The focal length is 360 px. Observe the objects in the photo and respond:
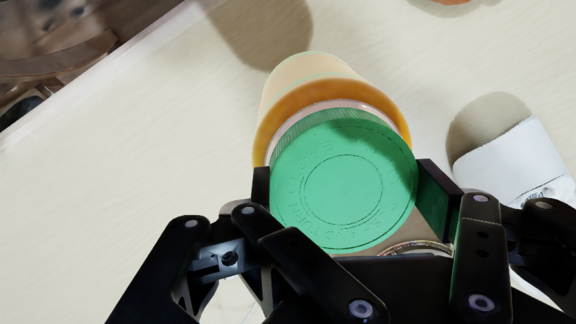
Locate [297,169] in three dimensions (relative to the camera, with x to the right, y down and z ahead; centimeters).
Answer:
(0.4, 0.3, 15.7)

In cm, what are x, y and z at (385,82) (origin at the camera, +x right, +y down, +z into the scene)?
(11.3, -9.2, 41.2)

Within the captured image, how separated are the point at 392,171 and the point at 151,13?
1.128m

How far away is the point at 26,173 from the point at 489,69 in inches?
22.81

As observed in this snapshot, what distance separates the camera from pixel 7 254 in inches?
19.84

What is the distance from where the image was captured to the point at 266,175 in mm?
153

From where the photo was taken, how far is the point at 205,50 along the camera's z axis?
0.395 metres

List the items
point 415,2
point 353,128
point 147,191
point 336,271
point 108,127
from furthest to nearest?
1. point 147,191
2. point 108,127
3. point 415,2
4. point 353,128
5. point 336,271

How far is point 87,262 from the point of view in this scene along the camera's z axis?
511 mm

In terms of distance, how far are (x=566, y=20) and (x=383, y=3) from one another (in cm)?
20.2

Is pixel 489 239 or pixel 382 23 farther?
pixel 382 23

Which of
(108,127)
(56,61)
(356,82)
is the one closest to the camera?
(356,82)

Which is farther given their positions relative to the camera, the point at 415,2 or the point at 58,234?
the point at 58,234

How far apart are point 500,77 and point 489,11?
7.6cm

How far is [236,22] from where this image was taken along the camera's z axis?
383 mm

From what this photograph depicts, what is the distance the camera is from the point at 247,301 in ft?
1.791

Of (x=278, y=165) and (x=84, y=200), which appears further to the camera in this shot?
(x=84, y=200)

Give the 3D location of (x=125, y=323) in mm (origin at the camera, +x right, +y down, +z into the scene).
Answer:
(-36, 36, 79)

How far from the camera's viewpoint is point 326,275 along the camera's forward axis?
0.085 m

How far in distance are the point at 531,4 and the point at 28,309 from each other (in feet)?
2.583

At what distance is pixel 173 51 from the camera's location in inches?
15.53

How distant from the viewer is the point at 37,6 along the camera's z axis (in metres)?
1.068

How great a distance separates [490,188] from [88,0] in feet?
3.854
